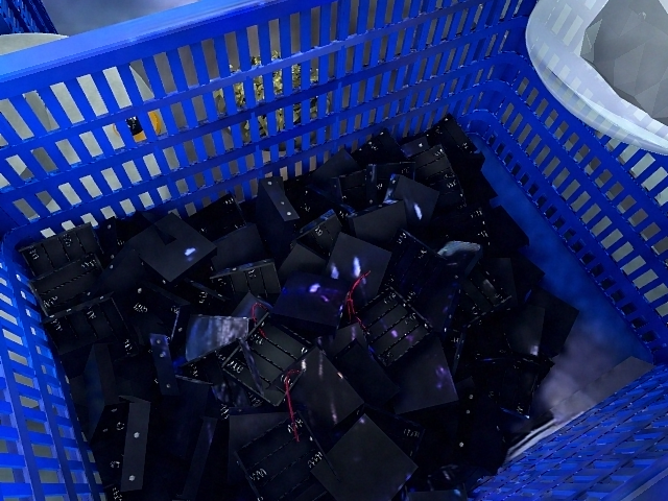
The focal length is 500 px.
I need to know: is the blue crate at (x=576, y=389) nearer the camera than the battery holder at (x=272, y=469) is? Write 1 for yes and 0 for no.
0
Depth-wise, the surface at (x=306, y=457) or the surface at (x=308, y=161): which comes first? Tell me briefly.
Looks like the surface at (x=306, y=457).
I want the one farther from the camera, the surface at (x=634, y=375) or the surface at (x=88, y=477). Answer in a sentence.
The farther one is the surface at (x=634, y=375).
